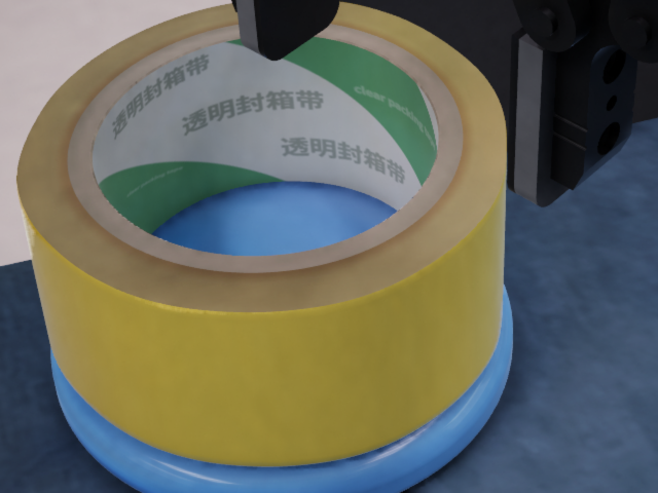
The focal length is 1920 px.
### The point at (367, 120) or the yellow tape roll at (314, 334): which one is farther away from the camera?
the point at (367, 120)

### The point at (115, 382) or the point at (516, 270): which one is farther away from the camera?
the point at (516, 270)

### The point at (172, 325) or the point at (531, 141): which one is farther away from the camera?
the point at (172, 325)

### The point at (297, 226) or the point at (540, 70): which one is farther away from the camera?
the point at (297, 226)

### What's the length of the vector from the yellow tape roll at (314, 334) to the point at (115, 382)? Measure in inches.
about 2.0 inches

### How long would a straight line from the point at (516, 270) to the point at (531, 141) be? Measure in inches.
about 5.7 inches

